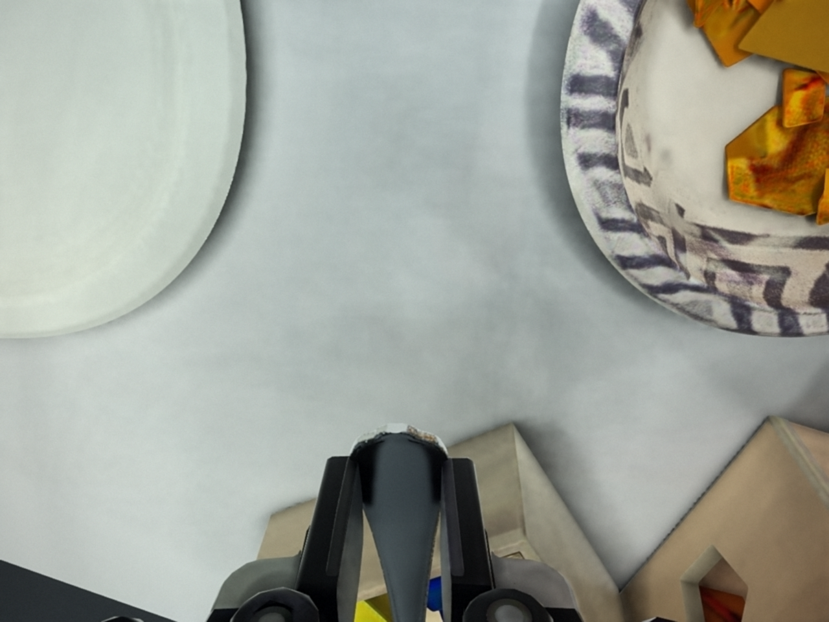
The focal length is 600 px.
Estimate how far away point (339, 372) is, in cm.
24.8
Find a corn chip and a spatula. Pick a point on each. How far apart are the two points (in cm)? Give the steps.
Corn chip: at (807, 110), depth ≈ 17.8 cm
Spatula: at (397, 472), depth ≈ 11.8 cm
Offset across the image ≈ 15.1 cm
Depth offset = 17.8 - 11.8 = 6.0 cm
Distance = sqrt(offset across the image^2 + depth offset^2) = sqrt(15.1^2 + 6.0^2) = 16.2 cm
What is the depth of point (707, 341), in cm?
23.1
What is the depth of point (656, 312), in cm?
22.6
